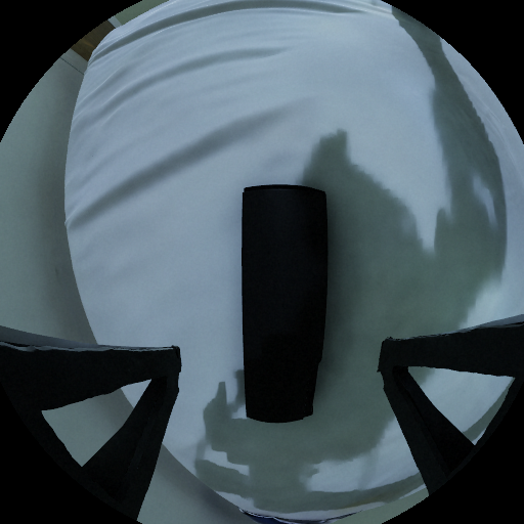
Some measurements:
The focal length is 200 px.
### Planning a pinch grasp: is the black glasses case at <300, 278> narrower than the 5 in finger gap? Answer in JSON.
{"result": true}

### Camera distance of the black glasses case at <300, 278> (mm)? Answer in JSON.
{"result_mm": 107}

